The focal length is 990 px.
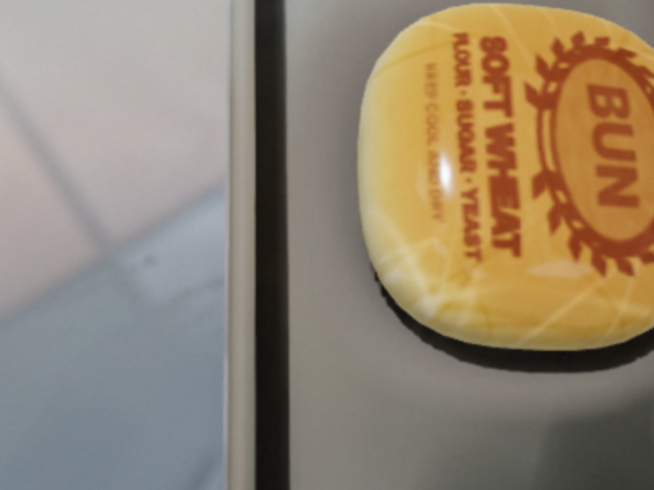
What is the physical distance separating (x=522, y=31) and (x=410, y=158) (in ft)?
0.156

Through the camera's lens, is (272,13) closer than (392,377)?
No

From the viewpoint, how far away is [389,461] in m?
0.258

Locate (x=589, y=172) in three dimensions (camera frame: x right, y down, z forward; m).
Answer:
(0.065, -0.018, 0.251)

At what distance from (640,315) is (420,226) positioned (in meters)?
0.061

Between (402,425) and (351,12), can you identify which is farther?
(351,12)

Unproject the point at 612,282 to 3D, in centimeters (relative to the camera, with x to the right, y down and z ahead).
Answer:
(7.1, 0.9, 25.0)

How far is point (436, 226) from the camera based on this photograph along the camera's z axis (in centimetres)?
24.5

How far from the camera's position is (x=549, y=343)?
0.842 ft

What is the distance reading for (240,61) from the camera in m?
0.216

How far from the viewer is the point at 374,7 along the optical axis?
29.3 cm

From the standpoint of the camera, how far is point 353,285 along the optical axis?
268 millimetres

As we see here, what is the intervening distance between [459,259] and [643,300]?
0.049 metres

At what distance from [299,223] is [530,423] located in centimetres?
8.2

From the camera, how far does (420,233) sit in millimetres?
246

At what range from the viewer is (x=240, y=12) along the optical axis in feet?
0.718
